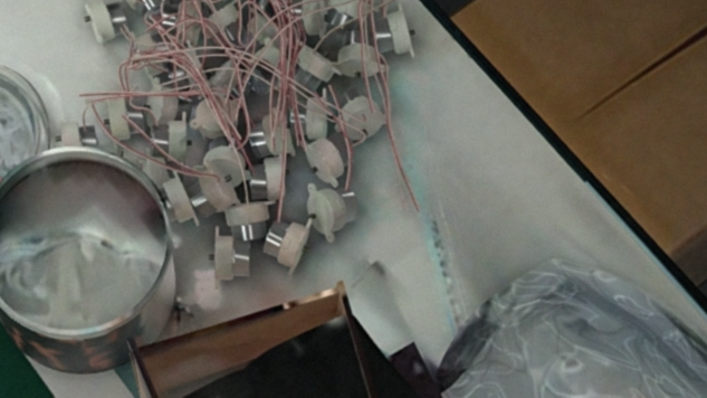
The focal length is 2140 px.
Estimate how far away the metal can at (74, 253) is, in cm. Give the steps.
Real span ~ 15.9 cm
Opposite edges: (68, 146), (82, 374)
Span in the image = sqrt((82 - 68)**2 + (374 - 146)**2) = 228 px
Depth = focal length * real span / span in the image = 2140 * 15.9 / 228 = 149.2 cm
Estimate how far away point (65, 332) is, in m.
1.41
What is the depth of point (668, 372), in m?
1.44
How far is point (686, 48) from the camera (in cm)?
185.6
